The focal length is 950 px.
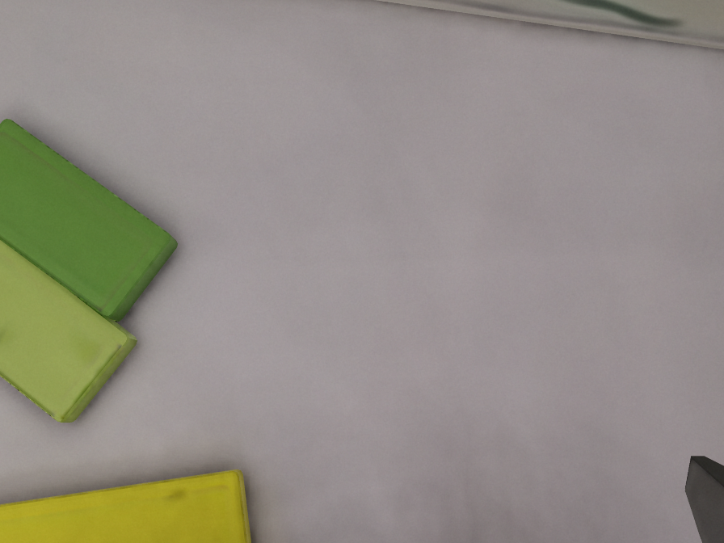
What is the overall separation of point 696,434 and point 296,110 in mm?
153

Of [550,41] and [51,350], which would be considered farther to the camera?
[550,41]

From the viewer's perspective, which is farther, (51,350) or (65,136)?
(65,136)

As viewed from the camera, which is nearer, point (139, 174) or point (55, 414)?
point (55, 414)

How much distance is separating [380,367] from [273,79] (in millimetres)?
94

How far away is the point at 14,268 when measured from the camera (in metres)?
0.270

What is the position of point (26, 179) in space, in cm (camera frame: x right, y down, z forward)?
(-9.6, -2.6, 27.3)

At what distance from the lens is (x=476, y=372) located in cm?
27.9

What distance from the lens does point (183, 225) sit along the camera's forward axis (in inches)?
11.22

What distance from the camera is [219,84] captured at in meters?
0.292

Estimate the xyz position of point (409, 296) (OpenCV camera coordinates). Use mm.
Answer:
(14, 8, 282)

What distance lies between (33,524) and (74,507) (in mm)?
12

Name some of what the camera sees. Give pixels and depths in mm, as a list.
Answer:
- light green block [79,351]: 267 mm

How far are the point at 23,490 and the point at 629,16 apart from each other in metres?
0.226

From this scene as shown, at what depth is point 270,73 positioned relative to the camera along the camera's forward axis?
11.51 inches

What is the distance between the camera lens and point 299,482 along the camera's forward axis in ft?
0.899

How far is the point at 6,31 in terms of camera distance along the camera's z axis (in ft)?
0.964

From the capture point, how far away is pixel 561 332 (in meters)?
0.281
